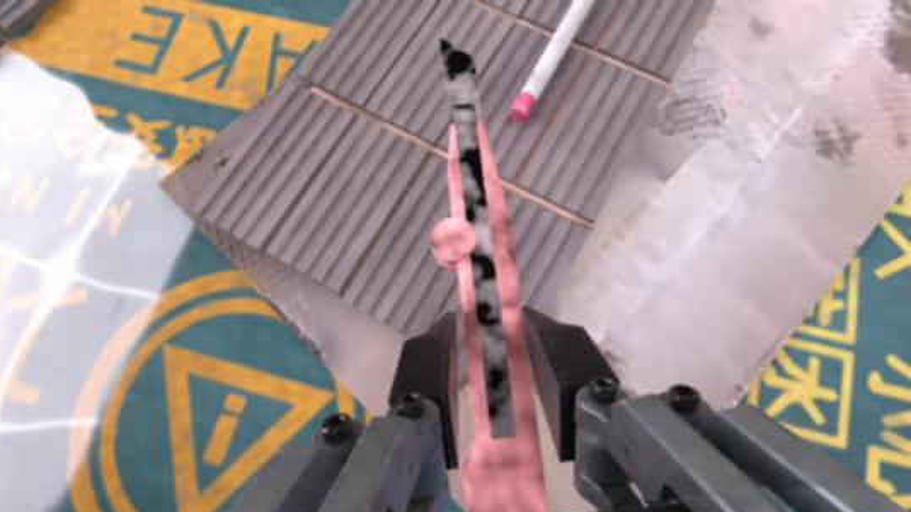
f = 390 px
### What's the sideways correction so the jaws line up with the white marker pen? (in cm) Format: JSON Count left as positive.
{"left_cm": -6.2}

### How far is the white marker pen in front of your fingers, counting only the gripper's forward direction? (in cm) Format: JSON
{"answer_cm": 14.1}

### Self-check: in my camera frame, up or down to aim at the white marker pen? Format: JSON
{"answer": "up"}

